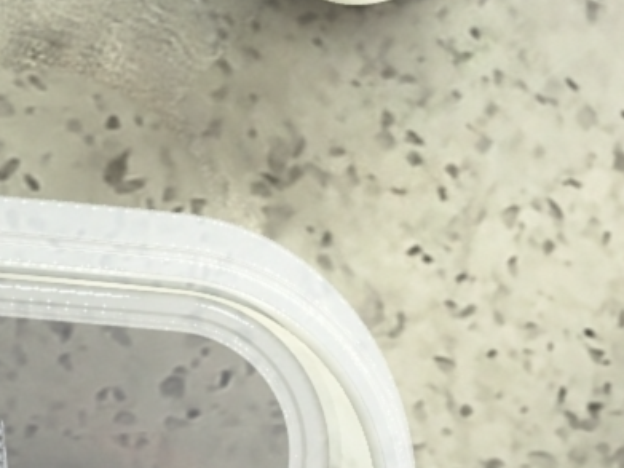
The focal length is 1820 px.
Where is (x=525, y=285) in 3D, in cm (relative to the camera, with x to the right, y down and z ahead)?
(4.2, 1.0, 35.5)

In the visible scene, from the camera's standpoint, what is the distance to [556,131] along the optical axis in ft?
1.16

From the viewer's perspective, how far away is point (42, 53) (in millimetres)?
348

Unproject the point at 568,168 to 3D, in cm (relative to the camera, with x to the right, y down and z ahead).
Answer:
(5.0, -1.3, 35.4)

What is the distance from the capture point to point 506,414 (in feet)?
1.17

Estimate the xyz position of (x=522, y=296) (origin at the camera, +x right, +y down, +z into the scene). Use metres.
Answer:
(0.041, 0.012, 0.355)

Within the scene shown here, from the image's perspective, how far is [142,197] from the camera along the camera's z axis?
350mm

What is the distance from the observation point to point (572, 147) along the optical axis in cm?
35.4

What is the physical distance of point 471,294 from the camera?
1.162ft

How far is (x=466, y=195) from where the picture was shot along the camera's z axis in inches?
13.91

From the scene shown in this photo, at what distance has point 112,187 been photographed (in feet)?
1.15

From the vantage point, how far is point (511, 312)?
355 millimetres
